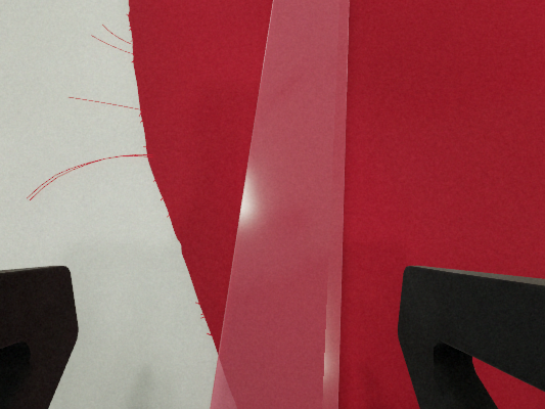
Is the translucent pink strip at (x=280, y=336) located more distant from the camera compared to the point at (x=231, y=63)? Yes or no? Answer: no
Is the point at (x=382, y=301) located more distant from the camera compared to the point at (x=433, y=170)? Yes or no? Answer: no
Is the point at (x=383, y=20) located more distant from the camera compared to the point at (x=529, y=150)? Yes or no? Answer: yes
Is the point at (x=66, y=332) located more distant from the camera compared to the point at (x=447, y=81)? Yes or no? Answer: no
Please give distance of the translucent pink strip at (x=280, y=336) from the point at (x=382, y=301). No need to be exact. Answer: 3cm
